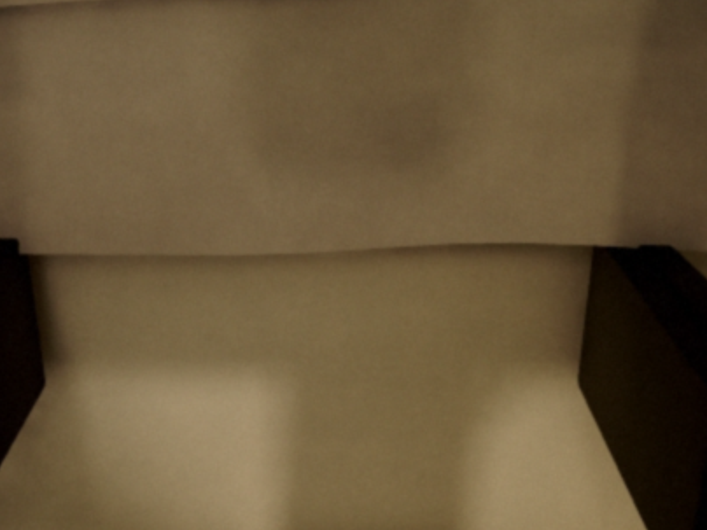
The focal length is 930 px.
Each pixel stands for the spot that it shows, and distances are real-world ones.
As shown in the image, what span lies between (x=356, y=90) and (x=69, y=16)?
34mm

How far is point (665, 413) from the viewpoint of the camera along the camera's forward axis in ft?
0.30

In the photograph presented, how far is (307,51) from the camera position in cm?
10.8

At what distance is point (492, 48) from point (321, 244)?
31 mm

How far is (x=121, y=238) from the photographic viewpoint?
0.11m

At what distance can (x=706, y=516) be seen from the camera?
0.278 ft

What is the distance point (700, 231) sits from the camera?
111 mm

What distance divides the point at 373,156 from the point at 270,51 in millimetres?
17

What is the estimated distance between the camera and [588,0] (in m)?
0.11

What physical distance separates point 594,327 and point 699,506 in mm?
36

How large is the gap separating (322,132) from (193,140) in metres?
0.02

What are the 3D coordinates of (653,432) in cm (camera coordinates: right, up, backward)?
(3.1, -1.7, -9.6)

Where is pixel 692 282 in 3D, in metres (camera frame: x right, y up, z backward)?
(0.037, -0.002, -0.101)

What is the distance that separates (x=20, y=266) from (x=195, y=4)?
0.127 ft

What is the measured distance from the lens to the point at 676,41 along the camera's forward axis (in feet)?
0.35

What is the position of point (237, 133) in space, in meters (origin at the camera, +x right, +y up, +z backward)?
(-0.014, 0.016, -0.112)

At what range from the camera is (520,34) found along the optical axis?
0.11 meters

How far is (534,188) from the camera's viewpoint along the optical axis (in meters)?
0.11
